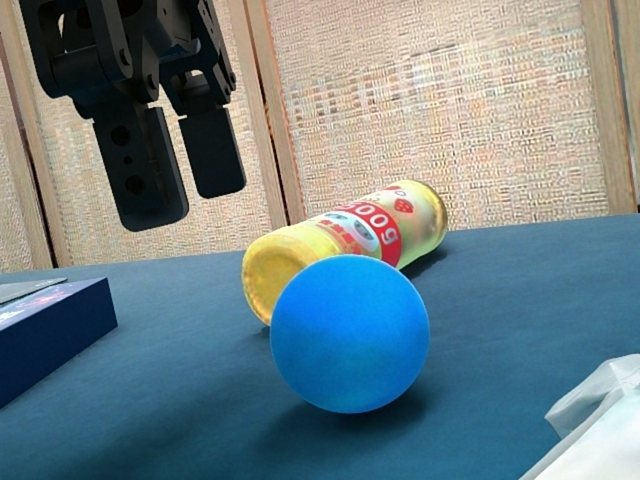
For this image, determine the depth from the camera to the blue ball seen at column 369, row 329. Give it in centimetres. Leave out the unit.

25.6

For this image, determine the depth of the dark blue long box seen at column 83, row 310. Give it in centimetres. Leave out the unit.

48.7

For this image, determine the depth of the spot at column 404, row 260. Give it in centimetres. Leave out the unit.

49.3

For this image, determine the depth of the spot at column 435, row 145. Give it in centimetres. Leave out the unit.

92.9

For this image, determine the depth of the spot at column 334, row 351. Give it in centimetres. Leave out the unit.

25.5

